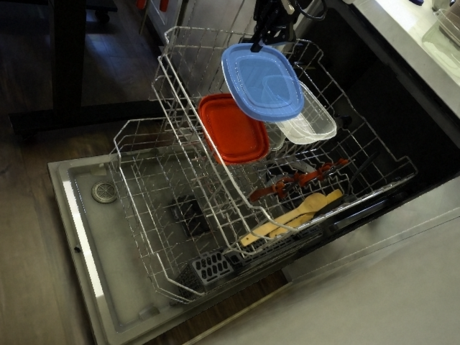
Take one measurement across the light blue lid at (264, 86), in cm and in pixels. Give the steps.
True size ≈ 17.8 cm
Edges: (243, 43), (282, 121)
Size in the image = √((282 − 243)² + (121 − 43)²) = 87 px
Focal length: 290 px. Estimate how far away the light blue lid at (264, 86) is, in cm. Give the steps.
Distance from the camera = focal length × true size / size in the image = 290 × 17.8 / 87 = 59.3 cm
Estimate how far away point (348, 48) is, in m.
1.09
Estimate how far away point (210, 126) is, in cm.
62.3
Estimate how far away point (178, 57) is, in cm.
147.5
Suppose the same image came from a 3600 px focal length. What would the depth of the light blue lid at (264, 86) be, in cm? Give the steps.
Distance from the camera = focal length × true size / size in the image = 3600 × 17.8 / 87 = 736.6 cm
